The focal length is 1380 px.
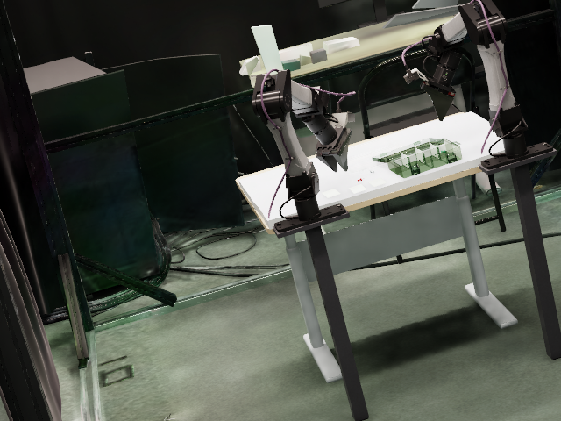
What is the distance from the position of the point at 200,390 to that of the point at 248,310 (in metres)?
0.609

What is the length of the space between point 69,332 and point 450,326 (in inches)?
62.34

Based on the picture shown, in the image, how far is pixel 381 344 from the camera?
4514mm

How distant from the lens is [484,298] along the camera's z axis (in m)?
4.600

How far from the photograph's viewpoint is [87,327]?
5.194 metres

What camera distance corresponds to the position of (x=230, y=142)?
18.823ft

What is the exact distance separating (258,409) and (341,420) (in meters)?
0.324

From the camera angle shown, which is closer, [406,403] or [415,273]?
[406,403]

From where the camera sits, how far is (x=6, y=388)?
2959 millimetres

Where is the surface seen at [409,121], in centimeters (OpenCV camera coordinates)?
(50.0, -34.4, 534.3)

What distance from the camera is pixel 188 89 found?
5711 mm

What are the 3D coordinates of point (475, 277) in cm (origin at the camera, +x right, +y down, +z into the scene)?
(64.9, 22.3, 459.7)

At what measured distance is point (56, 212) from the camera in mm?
5033

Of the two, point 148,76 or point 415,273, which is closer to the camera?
point 415,273

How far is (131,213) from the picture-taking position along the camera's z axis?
5.434 meters

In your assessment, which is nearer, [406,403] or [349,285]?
[406,403]

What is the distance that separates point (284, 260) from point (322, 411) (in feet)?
4.521
